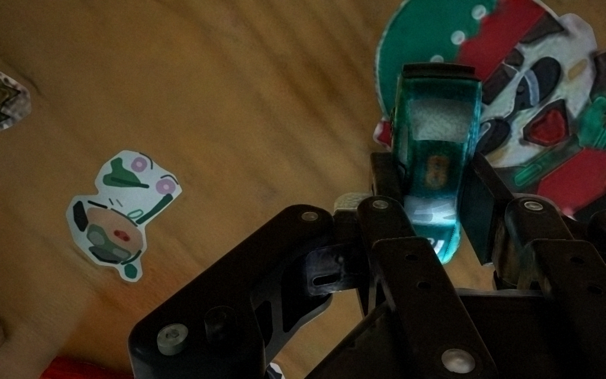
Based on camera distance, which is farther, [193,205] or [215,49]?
[193,205]

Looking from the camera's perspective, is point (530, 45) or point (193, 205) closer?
point (530, 45)

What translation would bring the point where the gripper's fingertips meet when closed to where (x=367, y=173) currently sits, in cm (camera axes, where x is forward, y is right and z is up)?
(2.3, -1.6, 0.2)

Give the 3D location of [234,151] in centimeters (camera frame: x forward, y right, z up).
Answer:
(19.1, -2.7, 1.5)

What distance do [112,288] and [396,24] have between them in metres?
0.171

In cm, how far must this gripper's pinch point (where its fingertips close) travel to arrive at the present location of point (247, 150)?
6.8

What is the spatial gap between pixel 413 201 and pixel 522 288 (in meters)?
0.052

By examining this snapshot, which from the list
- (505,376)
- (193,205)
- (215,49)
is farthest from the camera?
(193,205)

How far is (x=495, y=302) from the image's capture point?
0.093 m

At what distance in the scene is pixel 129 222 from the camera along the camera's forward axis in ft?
0.688

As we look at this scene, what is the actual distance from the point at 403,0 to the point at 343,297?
128 millimetres

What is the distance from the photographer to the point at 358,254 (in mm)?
122

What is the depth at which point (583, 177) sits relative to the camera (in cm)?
18.6

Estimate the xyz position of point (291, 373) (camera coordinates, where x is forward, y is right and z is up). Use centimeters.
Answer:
(24.4, -0.6, -9.3)

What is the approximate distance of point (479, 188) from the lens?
0.468 ft

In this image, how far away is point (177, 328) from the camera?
0.082 m

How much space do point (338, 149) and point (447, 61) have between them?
1.99 inches

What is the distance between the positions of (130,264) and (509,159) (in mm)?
168

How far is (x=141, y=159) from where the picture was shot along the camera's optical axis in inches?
7.69

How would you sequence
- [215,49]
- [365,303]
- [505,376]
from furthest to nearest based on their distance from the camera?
[215,49] > [365,303] > [505,376]

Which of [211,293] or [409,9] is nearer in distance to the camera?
[211,293]

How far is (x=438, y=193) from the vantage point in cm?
15.0

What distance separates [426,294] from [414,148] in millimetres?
69

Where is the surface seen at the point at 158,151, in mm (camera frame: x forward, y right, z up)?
(193, -58, 15)

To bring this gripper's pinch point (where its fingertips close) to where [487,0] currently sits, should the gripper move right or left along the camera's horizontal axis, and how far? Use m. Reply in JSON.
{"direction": "right", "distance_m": 0.019}

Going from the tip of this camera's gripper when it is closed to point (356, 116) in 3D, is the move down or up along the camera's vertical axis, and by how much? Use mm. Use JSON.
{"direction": "up", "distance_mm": 23}

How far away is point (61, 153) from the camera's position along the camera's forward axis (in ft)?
0.646
